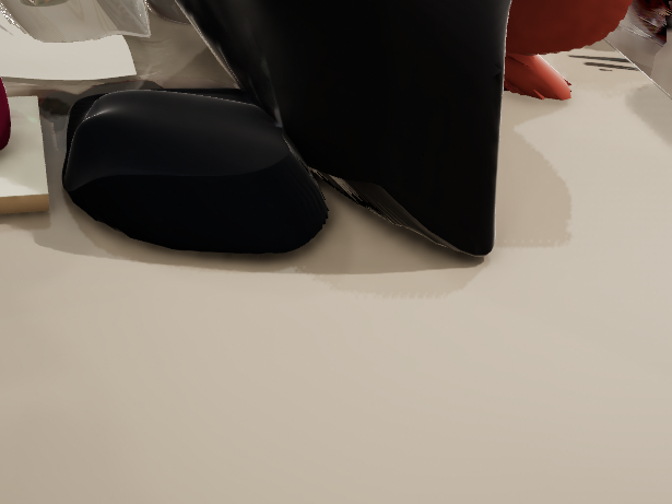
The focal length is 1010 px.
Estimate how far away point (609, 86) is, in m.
1.019
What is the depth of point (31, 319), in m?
0.685
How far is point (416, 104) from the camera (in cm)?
77.5
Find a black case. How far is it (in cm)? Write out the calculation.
Location: (183, 151)
Opposite edges: (63, 164), (311, 173)
Size in pixels = √((311 − 63)² + (173 − 164)²) = 248 px
Real size ≈ 19.8 cm
Depth = focal length × real size / size in pixels = 1010 × 19.8 / 248 = 80.6 cm
